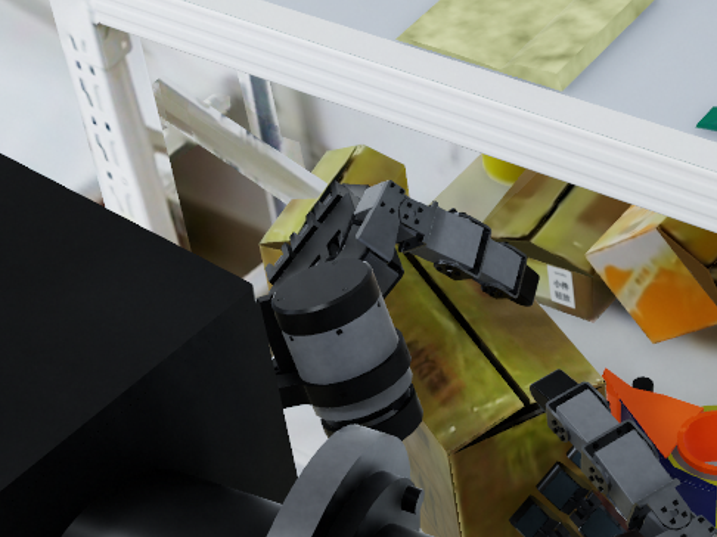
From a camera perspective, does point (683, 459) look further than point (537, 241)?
No

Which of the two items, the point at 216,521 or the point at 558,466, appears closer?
the point at 216,521

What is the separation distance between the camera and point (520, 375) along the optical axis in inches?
57.45

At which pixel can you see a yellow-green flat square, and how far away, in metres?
(508, 28), 1.341 metres

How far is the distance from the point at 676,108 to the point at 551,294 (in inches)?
23.35

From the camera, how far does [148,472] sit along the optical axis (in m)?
0.788

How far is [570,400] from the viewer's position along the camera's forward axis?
1.321m

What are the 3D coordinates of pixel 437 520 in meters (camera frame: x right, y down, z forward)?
(0.060, 0.191, 1.537)

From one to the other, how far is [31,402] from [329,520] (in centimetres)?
12.5

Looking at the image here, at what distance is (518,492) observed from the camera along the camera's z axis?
4.887 ft

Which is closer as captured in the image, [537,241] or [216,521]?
[216,521]

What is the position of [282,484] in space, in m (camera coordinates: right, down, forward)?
(-0.032, 0.092, 0.861)

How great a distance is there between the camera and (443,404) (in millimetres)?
1461

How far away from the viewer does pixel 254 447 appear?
836 millimetres

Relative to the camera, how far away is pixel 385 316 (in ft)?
4.034

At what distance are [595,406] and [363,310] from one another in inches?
7.71

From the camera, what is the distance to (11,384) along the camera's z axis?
772 mm

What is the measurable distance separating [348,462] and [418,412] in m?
0.518
